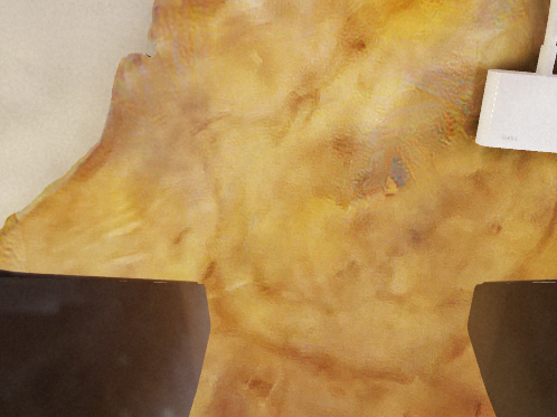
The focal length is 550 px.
Prompt: Measure how far the surface at (x=248, y=93) sits above or below the gripper's centerline in the wrist view.
Response: Should be 0.6 centimeters up.

Prompt: In the direction the gripper is pointing, how far off is the white adapter at (x=535, y=96)?
Response: Still 9.9 centimeters.

Prompt: Is the surface at (x=454, y=113) positioned less than 6 centimeters from the arm's fingertips? True or false?
Response: False.

Prompt: Along the line the hand is pointing, how far ahead of the fingertips does the surface at (x=528, y=147) lie?
Response: That'd be 9.5 centimeters.

